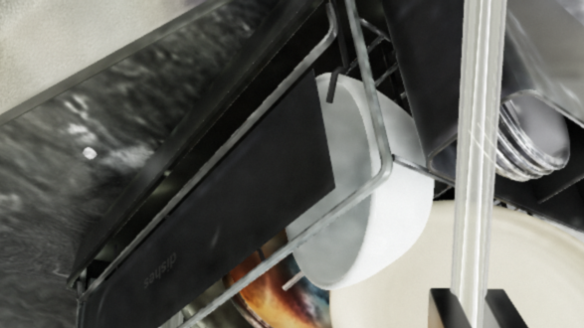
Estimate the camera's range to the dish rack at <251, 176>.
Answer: Looking through the camera, the dish rack at <251, 176> is about 12.9 inches away.
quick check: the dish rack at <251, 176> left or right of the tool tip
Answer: To grasp the dish rack at <251, 176>, the jaws have to slide left.
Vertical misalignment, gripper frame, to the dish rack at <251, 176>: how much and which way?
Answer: In the tool frame, the up-or-down offset from the tool line to the dish rack at <251, 176> is 0.4 inches up.
